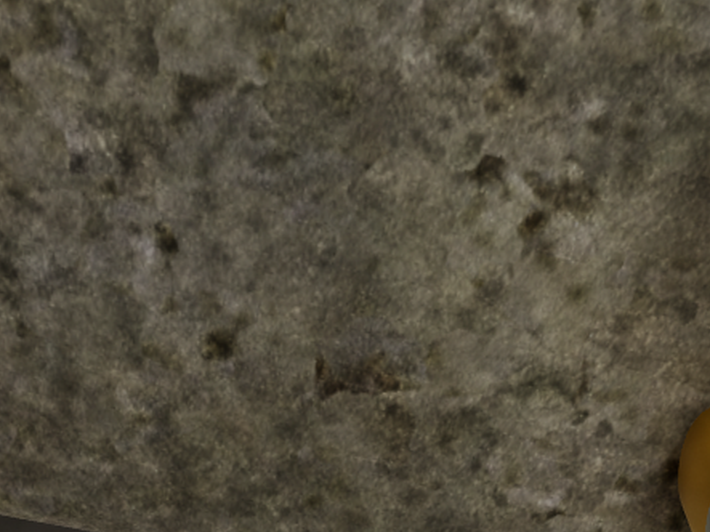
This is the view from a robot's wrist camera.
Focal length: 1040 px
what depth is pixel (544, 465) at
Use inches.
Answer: around 10.4 in
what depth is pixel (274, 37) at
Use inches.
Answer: around 9.0 in
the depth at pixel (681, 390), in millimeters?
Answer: around 256 mm
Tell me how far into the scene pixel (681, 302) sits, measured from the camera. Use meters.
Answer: around 0.247 m
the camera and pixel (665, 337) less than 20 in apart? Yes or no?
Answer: yes
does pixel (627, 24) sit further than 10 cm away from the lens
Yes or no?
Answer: yes
